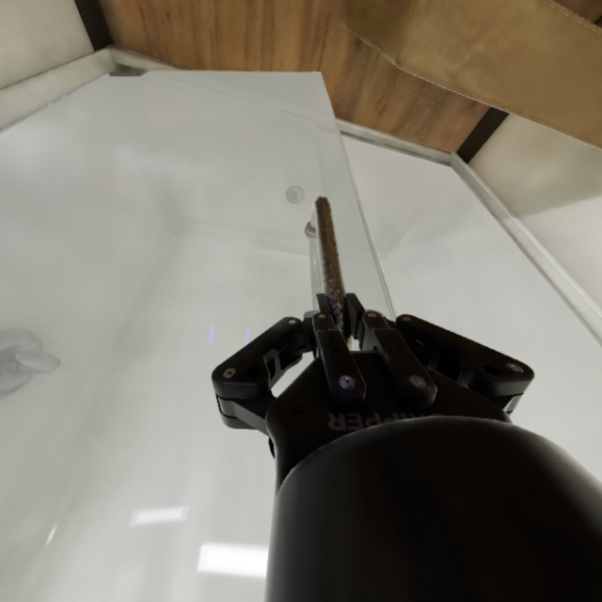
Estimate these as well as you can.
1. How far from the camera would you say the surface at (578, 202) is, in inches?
24.8 inches
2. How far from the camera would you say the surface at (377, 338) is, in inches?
3.8 inches
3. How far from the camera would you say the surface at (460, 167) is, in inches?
39.4 inches
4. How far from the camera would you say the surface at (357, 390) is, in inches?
2.7 inches
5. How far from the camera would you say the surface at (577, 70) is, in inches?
13.0 inches
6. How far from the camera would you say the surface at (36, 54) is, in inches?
20.4 inches
